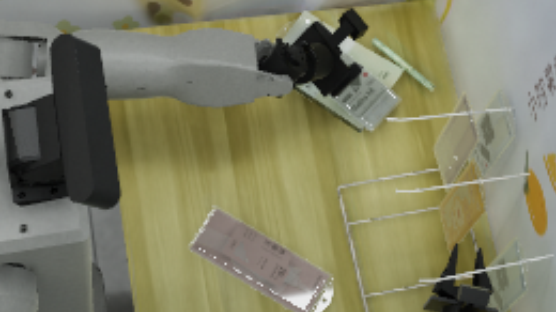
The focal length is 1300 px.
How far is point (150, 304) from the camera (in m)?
2.050
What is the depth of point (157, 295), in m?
2.058
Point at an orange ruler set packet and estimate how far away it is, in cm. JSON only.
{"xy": [471, 199], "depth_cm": 197.2}
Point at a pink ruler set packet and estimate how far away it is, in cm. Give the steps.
Position in the image: (259, 257)
Endpoints: (201, 226), (329, 303)
Apparent size = sqrt((329 - 201)^2 + (303 - 226)^2) = 149 px
True size: about 24.0 cm
Distance = focal length * true size / apparent size = 1300 * 24.0 / 149 = 209.4 cm
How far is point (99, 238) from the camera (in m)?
2.831
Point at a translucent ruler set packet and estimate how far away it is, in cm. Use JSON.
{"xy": [460, 131], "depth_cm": 203.2}
